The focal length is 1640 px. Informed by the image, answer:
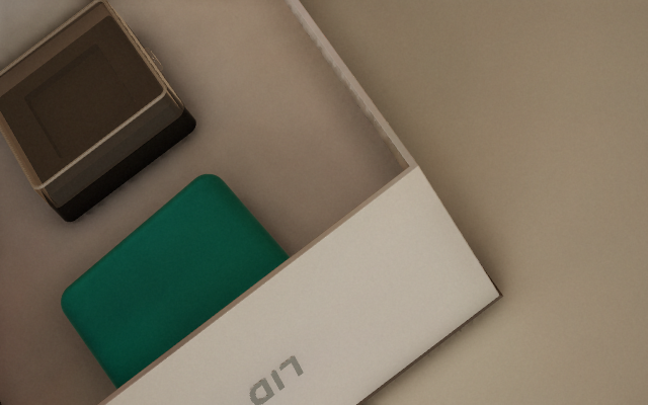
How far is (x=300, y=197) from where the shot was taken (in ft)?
1.267

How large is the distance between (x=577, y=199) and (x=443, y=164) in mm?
35

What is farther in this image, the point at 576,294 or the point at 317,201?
the point at 317,201

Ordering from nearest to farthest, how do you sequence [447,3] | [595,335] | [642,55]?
[595,335] → [642,55] → [447,3]

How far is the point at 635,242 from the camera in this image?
1.135 ft

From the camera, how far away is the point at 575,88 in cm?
37.4

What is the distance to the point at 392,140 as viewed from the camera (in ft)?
1.047

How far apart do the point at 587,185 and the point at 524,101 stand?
0.030 meters

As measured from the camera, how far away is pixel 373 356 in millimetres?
343

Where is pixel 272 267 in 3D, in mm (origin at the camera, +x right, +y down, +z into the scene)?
(-11, 14, 358)

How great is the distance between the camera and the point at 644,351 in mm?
332

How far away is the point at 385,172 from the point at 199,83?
6.5cm

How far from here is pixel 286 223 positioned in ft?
1.259

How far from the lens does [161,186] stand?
0.406 meters

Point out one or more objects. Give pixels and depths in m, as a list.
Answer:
- small black case (83, 125): 0.404 m

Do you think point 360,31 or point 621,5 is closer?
point 621,5

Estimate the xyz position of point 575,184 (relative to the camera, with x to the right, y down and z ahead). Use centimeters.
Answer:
(5.5, -0.4, 36.0)

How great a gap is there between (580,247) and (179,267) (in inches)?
3.51
